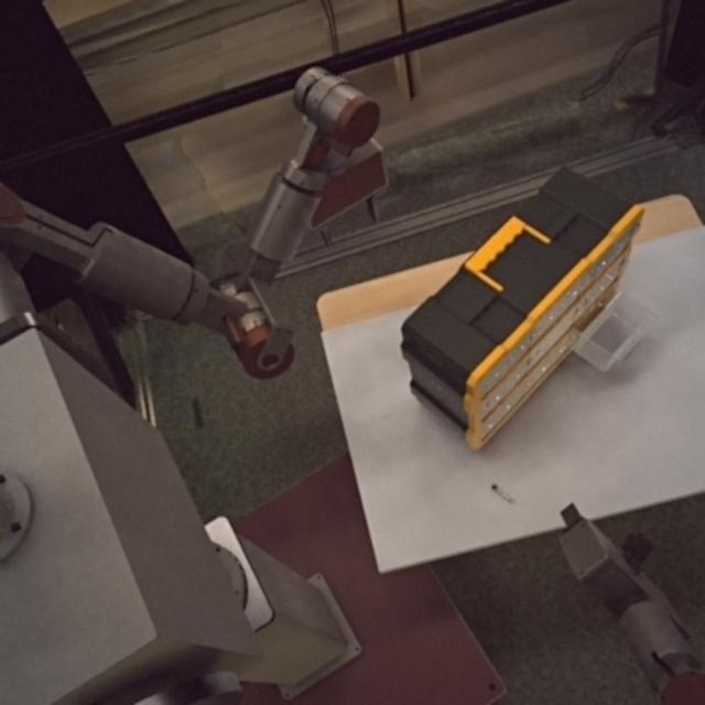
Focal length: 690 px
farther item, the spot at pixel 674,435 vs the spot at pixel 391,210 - The spot at pixel 391,210.
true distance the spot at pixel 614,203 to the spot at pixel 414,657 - 0.92 metres.
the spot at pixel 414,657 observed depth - 1.36 metres.
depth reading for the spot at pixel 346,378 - 1.37 metres.
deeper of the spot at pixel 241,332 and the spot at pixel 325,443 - The spot at pixel 325,443.
